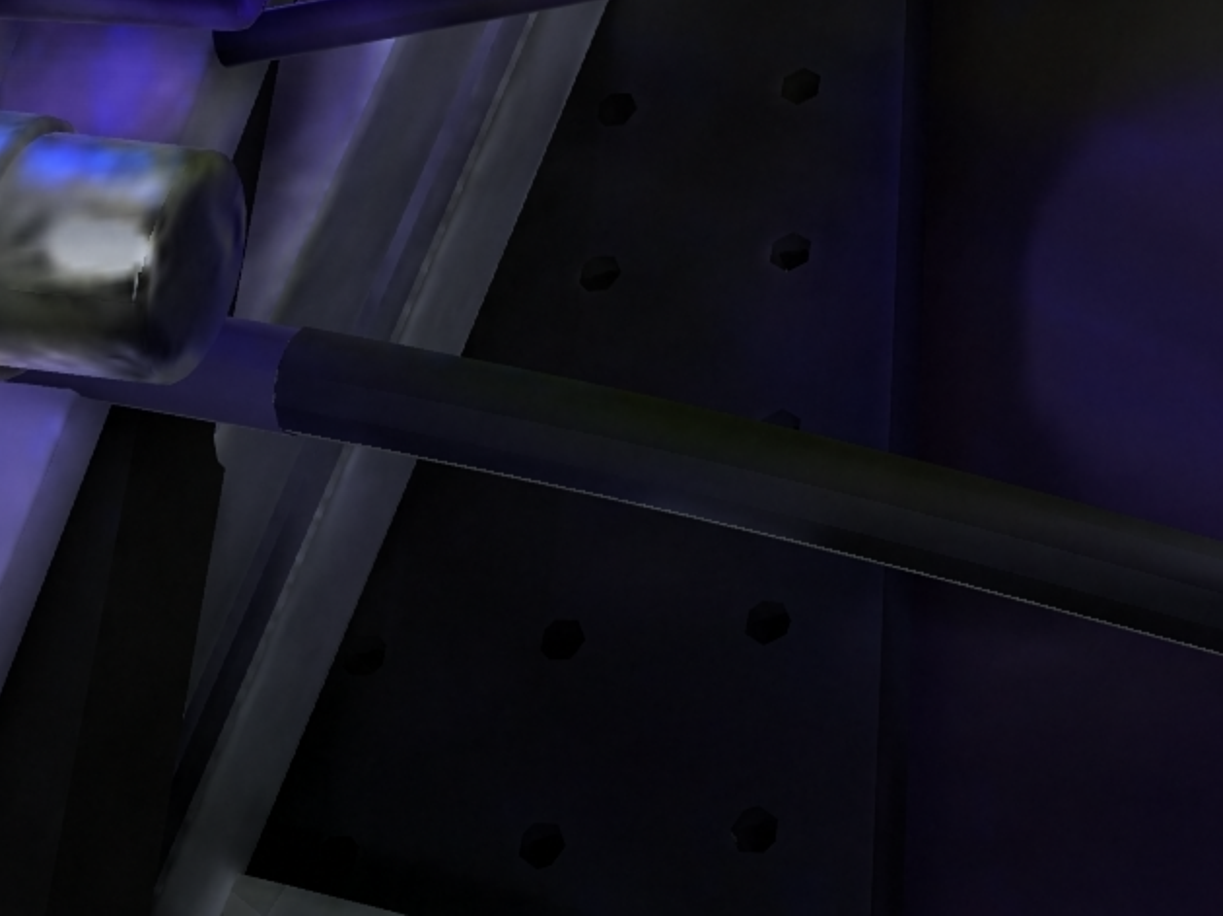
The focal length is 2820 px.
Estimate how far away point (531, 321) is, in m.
0.36
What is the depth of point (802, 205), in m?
0.36
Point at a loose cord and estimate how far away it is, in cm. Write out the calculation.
Pixel: (314, 368)
Endpoints: (1097, 622), (1123, 514)
Size in pixels = sqrt((1123 - 1097)**2 + (622 - 514)**2) = 111 px
Real size ~ 1.1 cm
Distance from the camera = focal length * real size / size in pixels = 2820 * 1.1 / 111 = 27.9 cm
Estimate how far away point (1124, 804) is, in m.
0.32
